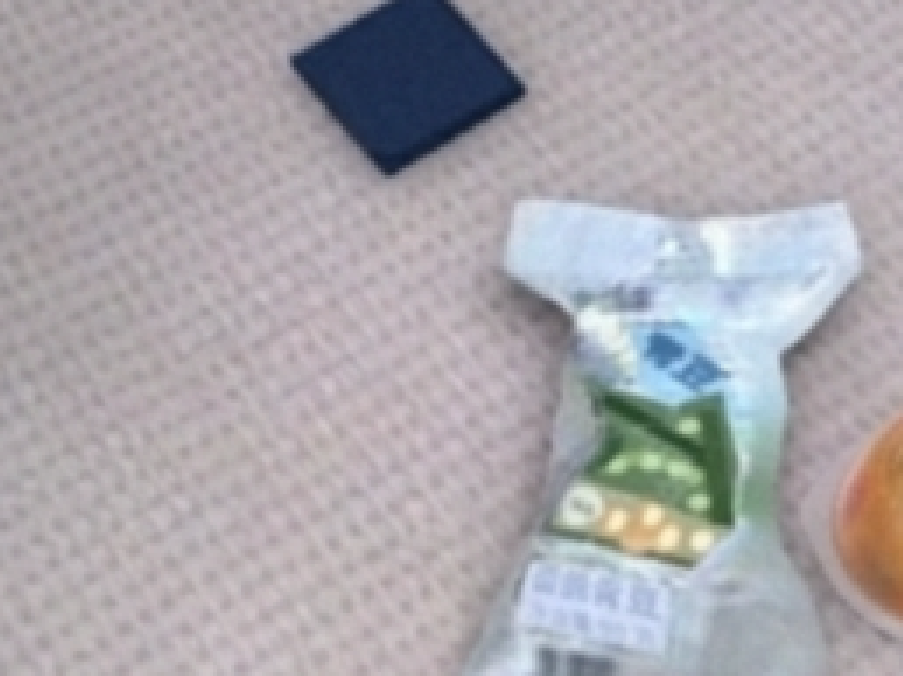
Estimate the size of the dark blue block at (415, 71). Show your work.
Physical span: about 6.7 cm
Edge pixels: (336, 119), (479, 34)
Apparent span = sqrt((479 - 336)^2 + (119 - 34)^2) = 166 px
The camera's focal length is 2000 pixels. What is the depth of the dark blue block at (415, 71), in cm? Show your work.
Depth = focal length * physical span / apparent span = 2000 * 6.7 / 166 = 80.7 cm
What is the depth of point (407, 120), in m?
0.751
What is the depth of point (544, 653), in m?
0.653
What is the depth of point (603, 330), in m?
0.679
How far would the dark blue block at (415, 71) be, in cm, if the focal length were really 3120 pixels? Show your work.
Depth = focal length * physical span / apparent span = 3120 * 6.7 / 166 = 125.9 cm
